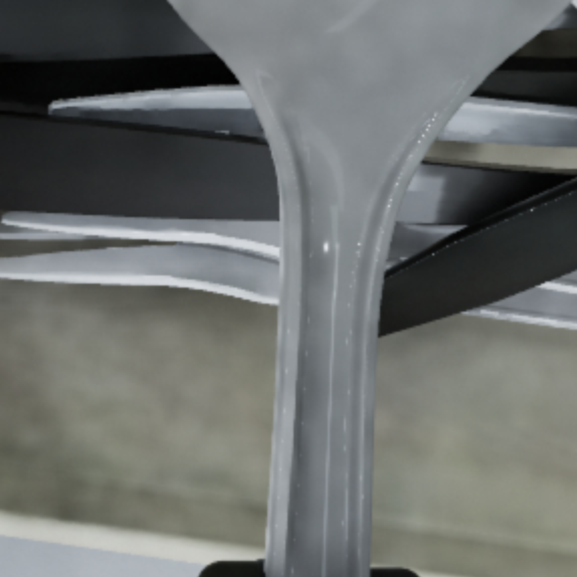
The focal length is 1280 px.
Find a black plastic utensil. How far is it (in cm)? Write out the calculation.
Location: (109, 181)
Endpoints: (6, 210), (14, 110)
Size in the image = √((14 − 6)² + (210 − 110)²) = 100 px
Physical size ≈ 1.3 cm
Depth = focal length × physical size / size in the image = 1280 × 1.3 / 100 = 16.6 cm
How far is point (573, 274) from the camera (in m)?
0.188
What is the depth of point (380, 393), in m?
0.183
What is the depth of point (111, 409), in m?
0.173
